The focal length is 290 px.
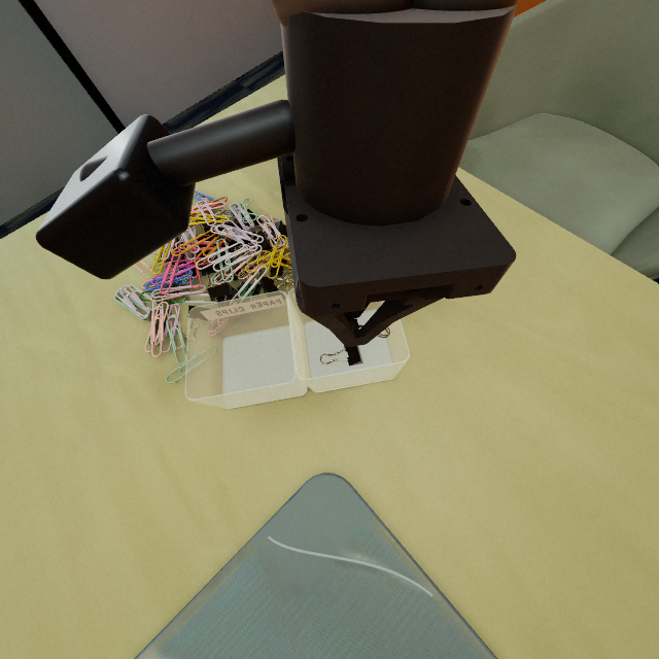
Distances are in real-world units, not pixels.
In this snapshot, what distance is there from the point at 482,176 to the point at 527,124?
0.21 m

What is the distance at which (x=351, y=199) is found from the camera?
8.6 cm

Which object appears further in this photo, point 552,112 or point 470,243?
point 552,112

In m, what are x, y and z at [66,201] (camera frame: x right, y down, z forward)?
(-0.079, -0.038, 0.086)

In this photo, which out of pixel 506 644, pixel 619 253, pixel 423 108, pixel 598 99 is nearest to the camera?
pixel 423 108

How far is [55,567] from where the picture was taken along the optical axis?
0.665ft

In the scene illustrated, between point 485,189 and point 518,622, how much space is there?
34.9 cm

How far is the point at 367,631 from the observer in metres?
0.17

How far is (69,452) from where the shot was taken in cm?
23.4

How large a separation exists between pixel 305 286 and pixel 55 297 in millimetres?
355

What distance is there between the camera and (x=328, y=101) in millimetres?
69

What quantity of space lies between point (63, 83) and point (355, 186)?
202.7 cm

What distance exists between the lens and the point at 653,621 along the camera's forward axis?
0.17 metres

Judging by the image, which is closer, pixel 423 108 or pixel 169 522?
pixel 423 108

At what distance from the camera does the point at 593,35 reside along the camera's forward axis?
0.65 m

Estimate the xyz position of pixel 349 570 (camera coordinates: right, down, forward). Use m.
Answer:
(0.013, 0.155, 0.185)

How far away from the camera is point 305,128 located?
80 millimetres

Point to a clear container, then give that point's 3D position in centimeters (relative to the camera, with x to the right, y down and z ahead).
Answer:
(283,343), at (-4.0, 1.2, 25.2)
